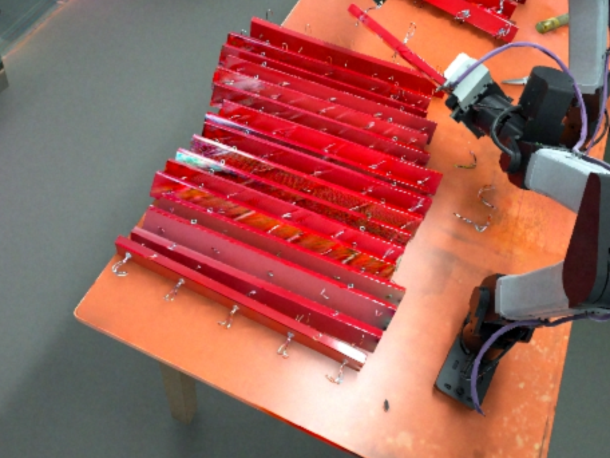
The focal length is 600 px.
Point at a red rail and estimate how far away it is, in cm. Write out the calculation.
Pixel: (285, 95)
Opposite edges: (214, 76), (427, 138)
Size in the image = √((427 - 214)² + (138 - 76)²) = 222 px
True size ≈ 40.3 cm
Depth = focal length × true size / size in the image = 600 × 40.3 / 222 = 108.9 cm
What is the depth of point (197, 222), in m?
0.94
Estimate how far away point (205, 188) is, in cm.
97.0
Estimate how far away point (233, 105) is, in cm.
105.5
